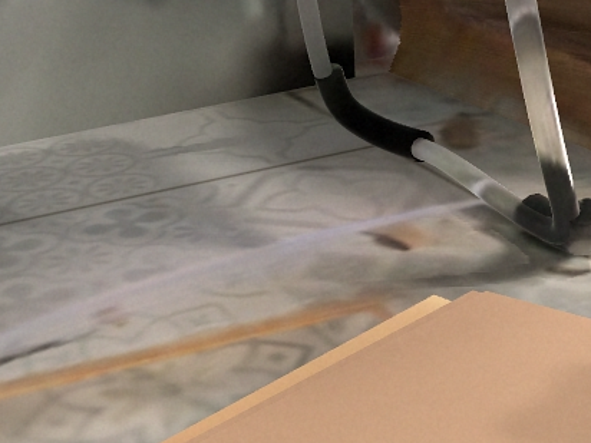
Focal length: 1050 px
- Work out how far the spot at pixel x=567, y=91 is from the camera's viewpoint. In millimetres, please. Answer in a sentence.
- The spot at pixel x=567, y=91 lies at roughly 768 mm from the camera.
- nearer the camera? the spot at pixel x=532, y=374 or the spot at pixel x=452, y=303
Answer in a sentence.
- Between the spot at pixel x=532, y=374 and the spot at pixel x=452, y=303, the one more in the foreground is the spot at pixel x=532, y=374.
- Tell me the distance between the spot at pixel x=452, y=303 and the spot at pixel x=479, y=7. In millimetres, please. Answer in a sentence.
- The distance of the spot at pixel x=452, y=303 from the spot at pixel x=479, y=7 is about 407 mm.
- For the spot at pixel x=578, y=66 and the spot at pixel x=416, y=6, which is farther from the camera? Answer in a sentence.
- Of the spot at pixel x=578, y=66 and the spot at pixel x=416, y=6, the one farther from the camera is the spot at pixel x=416, y=6.
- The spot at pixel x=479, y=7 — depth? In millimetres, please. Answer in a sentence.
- In this image, the depth of the spot at pixel x=479, y=7 is roughly 835 mm.
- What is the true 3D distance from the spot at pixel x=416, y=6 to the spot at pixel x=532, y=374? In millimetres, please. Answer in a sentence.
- The segment joining the spot at pixel x=416, y=6 and the spot at pixel x=532, y=374 has a length of 559 mm.
